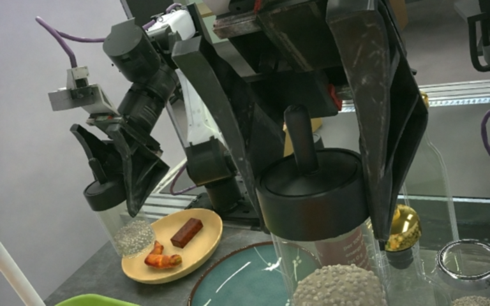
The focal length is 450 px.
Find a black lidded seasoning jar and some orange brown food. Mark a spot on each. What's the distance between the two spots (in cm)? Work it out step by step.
Black lidded seasoning jar: pixel (137, 241), depth ≈ 61.8 cm
Orange brown food: pixel (158, 263), depth ≈ 80.9 cm
Difference across the image ≈ 7.7 cm
Depth difference = 80.9 − 61.8 = 19.1 cm
Distance = √(difference across the image² + depth difference²) = √(7.7² + 19.1²) = 20.6 cm
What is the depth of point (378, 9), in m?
0.192
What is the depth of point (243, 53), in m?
0.263
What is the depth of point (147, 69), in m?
0.613
